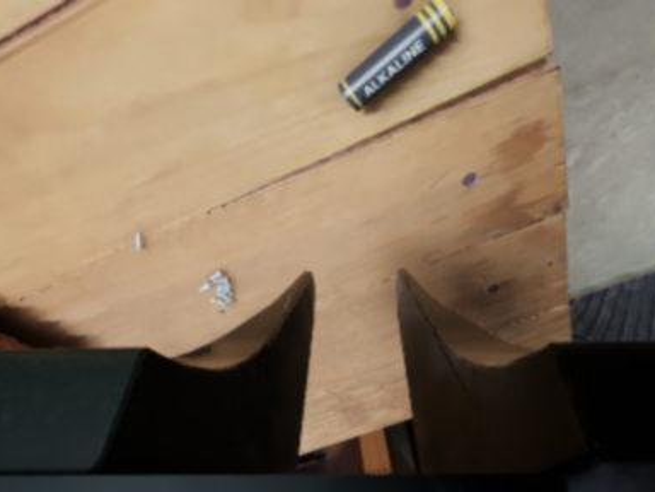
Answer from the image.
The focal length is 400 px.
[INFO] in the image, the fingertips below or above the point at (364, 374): Above.
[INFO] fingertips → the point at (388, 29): 95 mm.
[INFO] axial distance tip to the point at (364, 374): 29 mm.
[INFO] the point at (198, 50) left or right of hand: Left.
